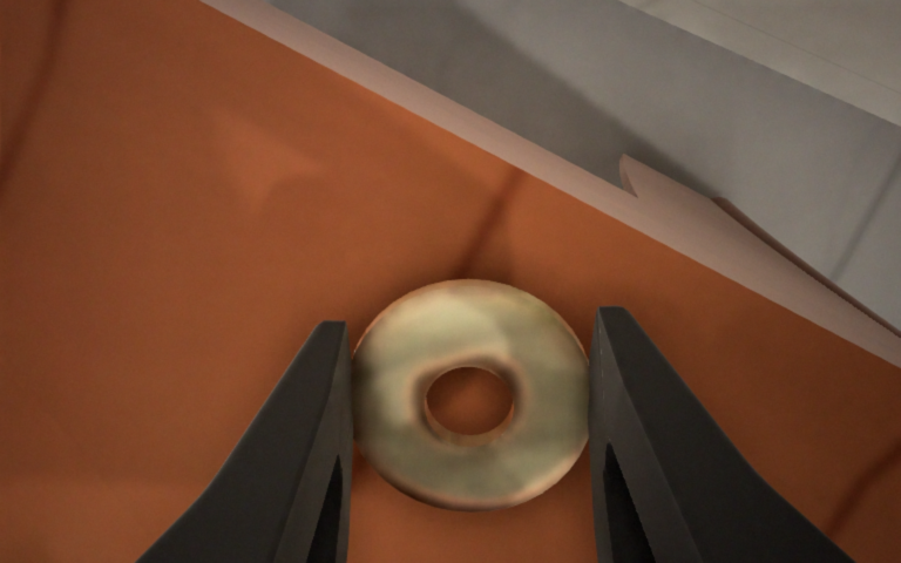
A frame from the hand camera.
**Does the white washer surpass 4 cm in width?**
nope

